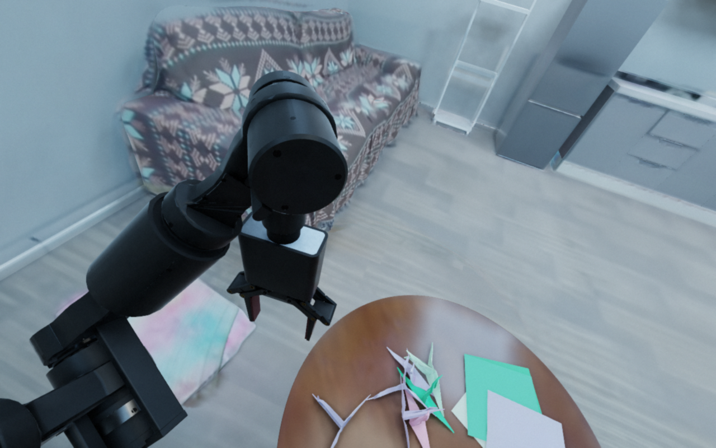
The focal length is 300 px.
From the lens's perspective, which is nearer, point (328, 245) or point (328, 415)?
point (328, 415)

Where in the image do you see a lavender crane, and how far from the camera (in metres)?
[411,414], 0.508 metres

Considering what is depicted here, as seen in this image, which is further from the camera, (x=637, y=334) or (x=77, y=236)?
(x=637, y=334)

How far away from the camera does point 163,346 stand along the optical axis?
1.054 m

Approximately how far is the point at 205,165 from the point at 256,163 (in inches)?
49.56

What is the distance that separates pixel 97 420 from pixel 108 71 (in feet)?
4.706

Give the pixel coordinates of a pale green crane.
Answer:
[419,363]

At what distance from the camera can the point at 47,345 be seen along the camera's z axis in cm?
27.8

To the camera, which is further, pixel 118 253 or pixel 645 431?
pixel 645 431

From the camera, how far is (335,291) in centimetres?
137.9

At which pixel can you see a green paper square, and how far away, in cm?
[518,383], 60.9 cm

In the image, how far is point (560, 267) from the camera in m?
1.836

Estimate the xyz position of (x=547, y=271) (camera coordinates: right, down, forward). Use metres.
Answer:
(1.135, 0.287, 1.782)

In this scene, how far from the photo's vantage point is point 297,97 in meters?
0.191

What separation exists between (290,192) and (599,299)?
2128mm

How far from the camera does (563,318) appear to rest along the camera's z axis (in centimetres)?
154.3

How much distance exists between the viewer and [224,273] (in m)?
1.329

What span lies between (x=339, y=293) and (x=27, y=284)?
3.912 feet

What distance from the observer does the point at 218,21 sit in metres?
1.363

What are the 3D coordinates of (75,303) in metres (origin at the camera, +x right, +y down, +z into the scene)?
(-0.259, 0.073, 0.273)
